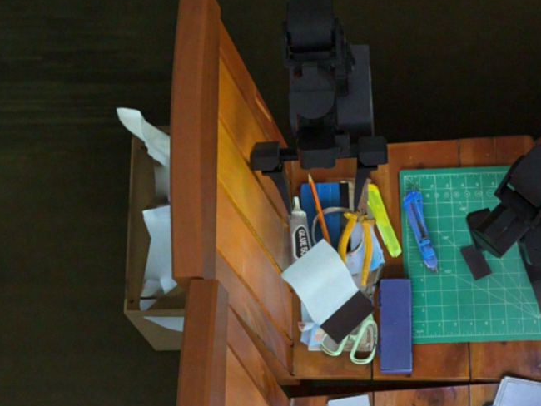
Input: depth from camera for the dark blue pencil case @ (394, 305)
[m]
Output: 1.87
Input: Check whether the distance from the camera to the spot at (323, 134) exceeds 1 m. Answer yes or no.
Output: Yes.
Input: Find the distance between the spot at (145, 201) and the camera. [m]
Output: 2.16
Input: I need to know: is the spot at (316, 186) over 1 m from the camera? Answer yes or no.
Output: Yes.
Input: the spot at (151, 135) further than 5 m from cam
Answer yes or no.
Output: No.
Input: What's the range from the camera to the spot at (166, 261) in m?
Output: 2.10
